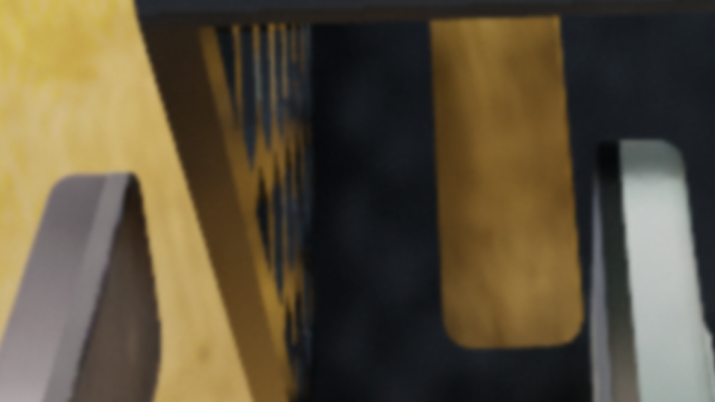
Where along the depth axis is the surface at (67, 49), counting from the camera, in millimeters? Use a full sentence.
The camera sees the surface at (67, 49) at a depth of 251 millimeters.
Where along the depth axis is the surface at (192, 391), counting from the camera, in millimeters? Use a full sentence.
The camera sees the surface at (192, 391) at a depth of 228 millimeters.
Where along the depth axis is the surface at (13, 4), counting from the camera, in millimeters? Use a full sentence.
The camera sees the surface at (13, 4) at a depth of 254 millimeters.
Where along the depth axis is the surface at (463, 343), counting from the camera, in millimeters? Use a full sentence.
The camera sees the surface at (463, 343) at a depth of 229 millimeters.
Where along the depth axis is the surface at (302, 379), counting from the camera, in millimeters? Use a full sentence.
The camera sees the surface at (302, 379) at a depth of 196 millimeters.
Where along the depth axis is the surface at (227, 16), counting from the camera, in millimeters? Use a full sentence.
The camera sees the surface at (227, 16) at a depth of 101 millimeters.
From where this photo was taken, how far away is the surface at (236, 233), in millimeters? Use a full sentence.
Along the camera's viewing axis, the surface at (236, 233) is 131 millimeters out.
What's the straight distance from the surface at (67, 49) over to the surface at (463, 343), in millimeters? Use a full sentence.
The distance from the surface at (67, 49) to the surface at (463, 343) is 75 millimeters.
